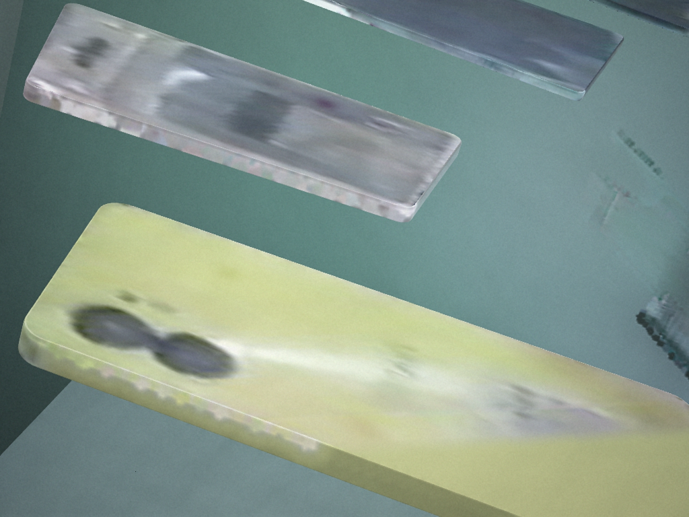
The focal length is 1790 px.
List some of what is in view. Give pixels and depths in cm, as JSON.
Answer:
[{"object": "yellow phone cover", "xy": [410, 442], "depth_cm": 42.6}, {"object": "translucent phone cover", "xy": [369, 176], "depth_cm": 54.9}]

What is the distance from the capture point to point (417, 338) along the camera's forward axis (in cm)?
46.8

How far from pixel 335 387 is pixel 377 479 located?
3.0 centimetres

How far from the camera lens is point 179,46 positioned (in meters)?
0.593

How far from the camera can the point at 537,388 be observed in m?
0.463

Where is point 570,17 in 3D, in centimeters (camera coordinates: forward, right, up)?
(72.8, 9.2, 9.8)

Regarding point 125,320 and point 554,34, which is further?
point 554,34

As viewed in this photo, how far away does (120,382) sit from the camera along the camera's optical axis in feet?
1.383

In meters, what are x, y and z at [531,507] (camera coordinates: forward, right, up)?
(0.417, 0.044, -0.058)

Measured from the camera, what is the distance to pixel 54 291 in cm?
44.0

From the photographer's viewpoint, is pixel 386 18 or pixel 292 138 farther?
pixel 386 18

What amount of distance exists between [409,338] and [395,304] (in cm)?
1.6

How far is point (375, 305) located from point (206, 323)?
2.07 inches

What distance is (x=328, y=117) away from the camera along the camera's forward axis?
0.578m

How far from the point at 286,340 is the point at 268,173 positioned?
101 millimetres

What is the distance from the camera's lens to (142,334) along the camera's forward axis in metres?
0.435

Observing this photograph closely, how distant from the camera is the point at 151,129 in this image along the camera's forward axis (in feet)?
1.769

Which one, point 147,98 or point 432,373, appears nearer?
point 432,373
